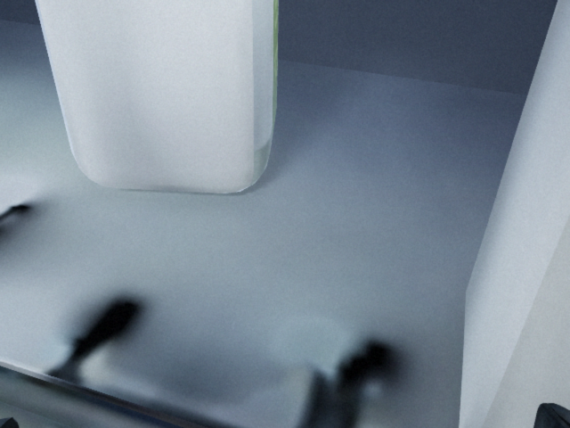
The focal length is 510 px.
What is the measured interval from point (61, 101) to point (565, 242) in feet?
0.610

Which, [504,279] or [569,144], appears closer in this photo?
[569,144]

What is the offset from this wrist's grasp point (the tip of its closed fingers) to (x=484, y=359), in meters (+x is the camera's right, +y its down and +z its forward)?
(0.049, -0.008, 0.025)

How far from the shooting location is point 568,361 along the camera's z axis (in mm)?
97

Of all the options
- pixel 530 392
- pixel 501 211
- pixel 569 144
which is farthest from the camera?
pixel 501 211

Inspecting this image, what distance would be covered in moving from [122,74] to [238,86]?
0.043 meters

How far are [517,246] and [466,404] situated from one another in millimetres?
48

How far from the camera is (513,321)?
4.00 inches

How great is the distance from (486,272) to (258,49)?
112mm

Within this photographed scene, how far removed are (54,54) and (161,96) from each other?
0.042 metres

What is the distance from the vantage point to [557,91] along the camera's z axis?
0.101 metres

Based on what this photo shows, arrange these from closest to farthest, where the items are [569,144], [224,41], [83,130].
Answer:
1. [569,144]
2. [224,41]
3. [83,130]

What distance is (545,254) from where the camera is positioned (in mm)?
91

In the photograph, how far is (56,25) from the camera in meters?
0.181

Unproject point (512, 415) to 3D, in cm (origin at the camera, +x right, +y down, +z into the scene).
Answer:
(4.9, 4.3, 11.0)

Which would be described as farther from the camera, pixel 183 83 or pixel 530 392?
pixel 183 83

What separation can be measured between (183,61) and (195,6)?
0.020 metres

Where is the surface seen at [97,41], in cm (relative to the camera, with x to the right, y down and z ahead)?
(-6.7, -6.1, 18.2)

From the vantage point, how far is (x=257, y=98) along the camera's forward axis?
201 millimetres

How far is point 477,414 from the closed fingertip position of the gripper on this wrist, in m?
0.053

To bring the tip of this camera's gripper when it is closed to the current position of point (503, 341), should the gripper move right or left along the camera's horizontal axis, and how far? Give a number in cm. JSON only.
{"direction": "right", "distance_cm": 4.7}

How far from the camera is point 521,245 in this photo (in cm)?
10.4

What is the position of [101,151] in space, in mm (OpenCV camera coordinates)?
(-75, -26, 208)

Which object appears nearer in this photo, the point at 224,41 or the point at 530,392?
the point at 530,392

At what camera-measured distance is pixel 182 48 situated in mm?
182

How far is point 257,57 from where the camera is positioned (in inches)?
7.53
